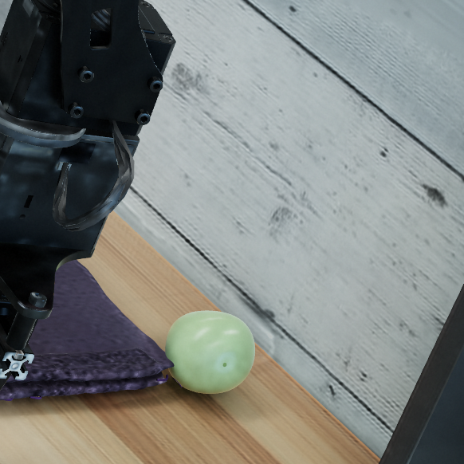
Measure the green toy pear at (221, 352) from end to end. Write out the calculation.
Physical size ≈ 3.5 cm
Opposite edges: (165, 352), (254, 352)
Apparent size = 254 − 165 = 89 px
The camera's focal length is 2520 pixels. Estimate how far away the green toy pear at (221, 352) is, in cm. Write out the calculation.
Distance from the camera = focal length × physical size / apparent size = 2520 × 3.5 / 89 = 99.1 cm
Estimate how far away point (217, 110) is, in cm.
103.1
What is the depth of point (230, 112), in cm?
102.6
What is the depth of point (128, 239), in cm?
106.7
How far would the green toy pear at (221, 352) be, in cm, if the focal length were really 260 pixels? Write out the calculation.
Distance from the camera = focal length × physical size / apparent size = 260 × 3.5 / 89 = 10.2 cm
